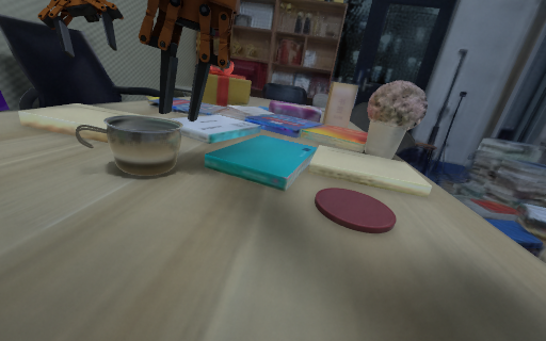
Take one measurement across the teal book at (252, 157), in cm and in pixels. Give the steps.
Physical span: about 13.4 cm
Edge pixels: (218, 149), (303, 170)
Span in the image = sqrt((303 - 218)^2 + (170 - 149)^2) = 88 px
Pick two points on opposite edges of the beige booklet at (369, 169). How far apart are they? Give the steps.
Physical span: about 18.3 cm
Edge pixels: (312, 158), (428, 182)
Span in the image = sqrt((428 - 312)^2 + (182 - 158)^2) = 118 px
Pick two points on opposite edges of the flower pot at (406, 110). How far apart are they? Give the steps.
Physical span: about 10.3 cm
Edge pixels: (369, 101), (406, 130)
Span in the image = sqrt((406 - 369)^2 + (130 - 101)^2) = 47 px
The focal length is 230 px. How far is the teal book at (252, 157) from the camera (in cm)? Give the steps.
Depth = focal length * physical span / span in the image = 230 * 13.4 / 88 = 35.0 cm
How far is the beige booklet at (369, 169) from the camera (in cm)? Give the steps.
Depth = focal length * physical span / span in the image = 230 * 18.3 / 118 = 35.7 cm
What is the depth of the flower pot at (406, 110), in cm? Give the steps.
Depth = focal length * physical span / span in the image = 230 * 10.3 / 47 = 50.4 cm
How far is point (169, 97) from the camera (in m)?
0.27
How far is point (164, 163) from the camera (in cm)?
28.0
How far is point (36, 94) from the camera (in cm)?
119.7
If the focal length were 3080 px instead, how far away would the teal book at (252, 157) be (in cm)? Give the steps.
Depth = focal length * physical span / span in the image = 3080 * 13.4 / 88 = 469.0 cm
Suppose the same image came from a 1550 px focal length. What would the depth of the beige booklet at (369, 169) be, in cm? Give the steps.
Depth = focal length * physical span / span in the image = 1550 * 18.3 / 118 = 240.4 cm
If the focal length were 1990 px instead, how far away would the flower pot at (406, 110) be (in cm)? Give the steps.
Depth = focal length * physical span / span in the image = 1990 * 10.3 / 47 = 436.1 cm
